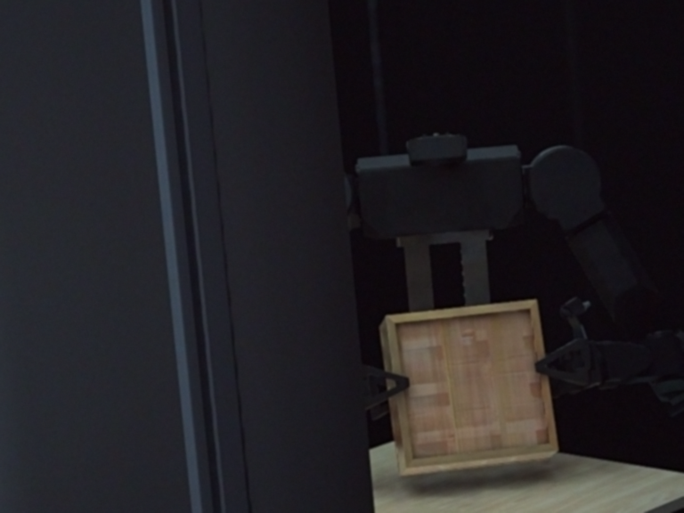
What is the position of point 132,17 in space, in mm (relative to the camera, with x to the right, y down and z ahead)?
(-178, -203, 2246)

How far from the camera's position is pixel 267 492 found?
235.4 centimetres

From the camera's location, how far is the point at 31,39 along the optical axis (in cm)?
221.4

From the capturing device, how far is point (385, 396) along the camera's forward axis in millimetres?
3887

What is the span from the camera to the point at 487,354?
12.888 feet

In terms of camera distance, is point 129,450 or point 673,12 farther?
point 673,12

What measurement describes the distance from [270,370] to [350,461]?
0.13 meters

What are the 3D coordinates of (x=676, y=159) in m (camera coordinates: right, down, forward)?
(0.619, -0.179, 4.911)

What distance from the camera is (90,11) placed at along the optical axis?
2.23 metres

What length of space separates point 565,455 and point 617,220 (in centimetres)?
109.5

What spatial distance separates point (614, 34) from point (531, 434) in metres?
1.28

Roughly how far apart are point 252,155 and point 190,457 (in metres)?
0.27

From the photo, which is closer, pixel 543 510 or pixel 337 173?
pixel 337 173

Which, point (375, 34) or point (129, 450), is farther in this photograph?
point (375, 34)

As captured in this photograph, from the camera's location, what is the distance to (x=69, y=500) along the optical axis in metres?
2.28

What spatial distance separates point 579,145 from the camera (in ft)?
16.82

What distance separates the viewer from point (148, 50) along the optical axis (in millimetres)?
2241
